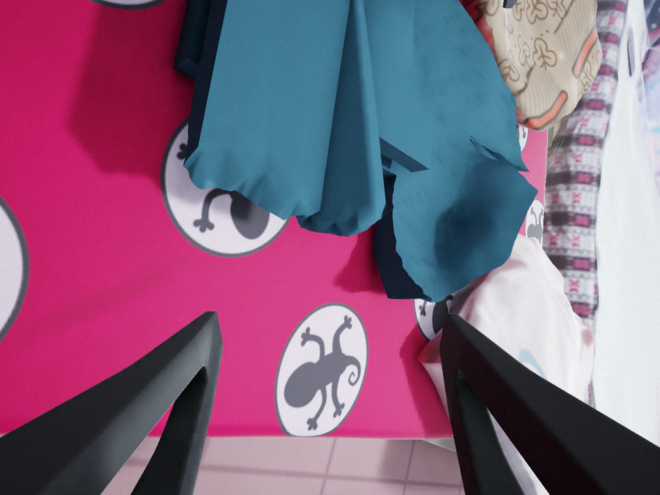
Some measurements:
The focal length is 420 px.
Q: Camera view: the teal garment located at (269, 112) left or right of the gripper? Answer in a sentence.
A: To line up with the teal garment located at (269, 112), the gripper must shift left.
Q: Straight-line distance, gripper fingertips to the surface at (48, 365)? Answer in a sentence.
A: The Euclidean distance from the gripper fingertips to the surface at (48, 365) is 20.0 cm.
Q: Sideways, where's the surface at (31, 322) compared to the fingertips? Answer in a sentence.
A: The side offset from the fingertips to the surface at (31, 322) works out to 16.5 cm to the left.
Q: Is the surface at (118, 360) left or right of the gripper, and by how much? Answer in a sentence.
A: The off-center distance of the surface at (118, 360) from the gripper centerline is 13.2 cm to the left.
